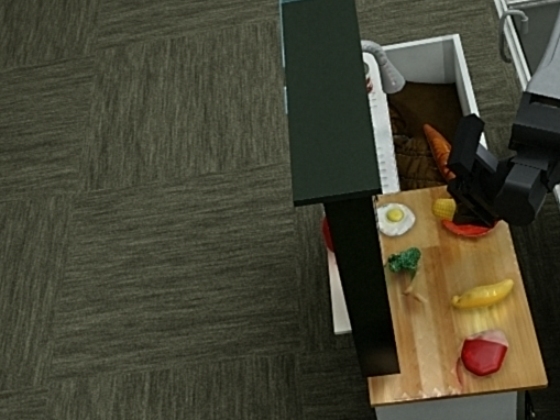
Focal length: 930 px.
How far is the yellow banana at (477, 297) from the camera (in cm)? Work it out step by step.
Physical size: about 9.2 cm
Opposite edges: (452, 304), (511, 289)
Apparent size = sqrt((511 - 452)^2 + (304 - 289)^2) = 61 px
Distance = focal length * physical size / apparent size = 930 * 9.2 / 61 = 140.3 cm
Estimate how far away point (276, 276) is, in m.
2.260
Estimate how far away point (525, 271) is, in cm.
212.4
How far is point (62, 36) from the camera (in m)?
3.065
